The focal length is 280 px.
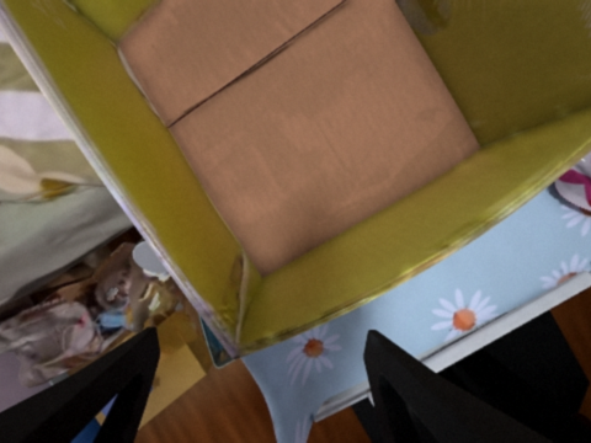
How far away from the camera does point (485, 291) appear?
0.28 meters

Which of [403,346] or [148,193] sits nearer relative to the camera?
[148,193]

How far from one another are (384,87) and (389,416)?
0.818 feet

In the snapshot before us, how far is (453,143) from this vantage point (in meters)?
0.26

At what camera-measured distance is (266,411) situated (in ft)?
3.55

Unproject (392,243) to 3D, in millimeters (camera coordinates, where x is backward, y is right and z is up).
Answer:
(-186, 61, -14)

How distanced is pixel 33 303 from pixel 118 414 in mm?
1405

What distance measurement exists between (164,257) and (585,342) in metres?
1.50

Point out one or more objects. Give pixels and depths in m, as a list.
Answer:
- brown cardboard [301,81]: 0.254 m
- yellow-green cardboard box [536,81]: 0.188 m

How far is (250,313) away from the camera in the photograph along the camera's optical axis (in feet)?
0.60

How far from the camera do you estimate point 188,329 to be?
3.251 ft

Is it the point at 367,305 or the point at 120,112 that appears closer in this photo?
the point at 120,112

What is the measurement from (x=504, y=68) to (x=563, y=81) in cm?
3.8

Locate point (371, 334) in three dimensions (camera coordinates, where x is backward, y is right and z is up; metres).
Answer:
(-0.103, 0.027, -0.041)

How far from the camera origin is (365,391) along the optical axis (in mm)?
286

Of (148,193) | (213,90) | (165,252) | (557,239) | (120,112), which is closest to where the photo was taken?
(165,252)

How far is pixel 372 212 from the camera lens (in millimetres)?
264

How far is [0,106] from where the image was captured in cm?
38.2
